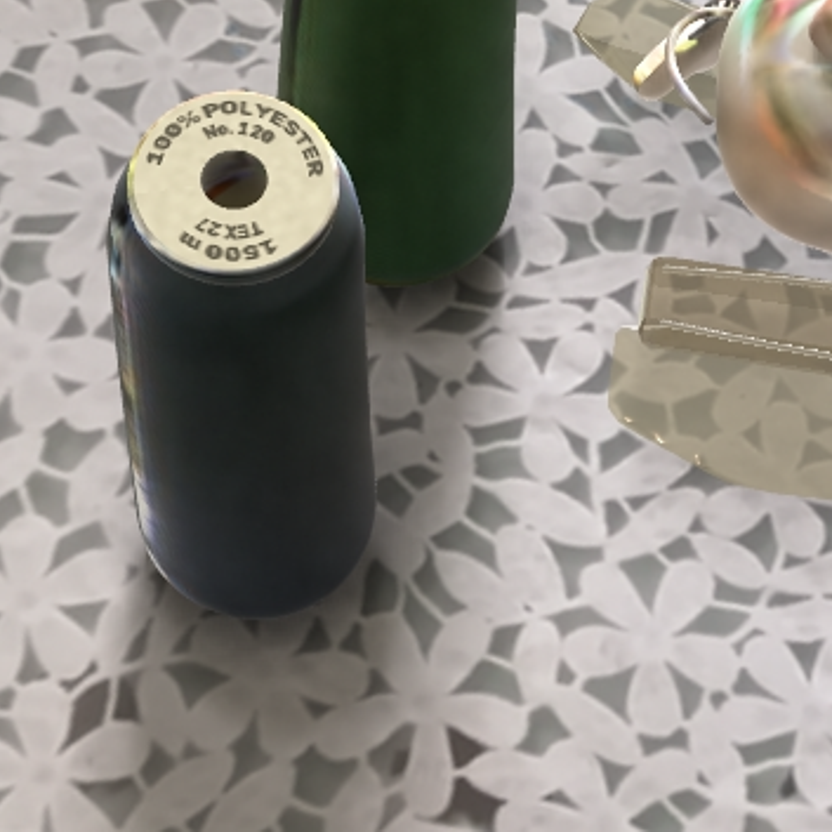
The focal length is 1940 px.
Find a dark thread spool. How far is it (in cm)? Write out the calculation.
Pixel: (236, 342)
Edge pixels: (118, 361), (367, 350)
Size in pixels = sqrt((367 - 118)^2 + (361 - 350)^2) = 249 px
True size: about 3.7 cm
Depth = focal length * true size / size in pixels = 1940 * 3.7 / 249 = 28.8 cm
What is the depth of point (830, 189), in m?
0.292
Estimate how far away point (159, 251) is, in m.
0.259
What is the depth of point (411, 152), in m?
0.355
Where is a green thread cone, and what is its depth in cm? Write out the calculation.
Pixel: (392, 107)
Edge pixels: (283, 27), (515, 33)
Size in pixels = sqrt((515 - 283)^2 + (33 - 27)^2) = 232 px
True size: about 4.1 cm
Depth = focal length * true size / size in pixels = 1940 * 4.1 / 232 = 34.3 cm
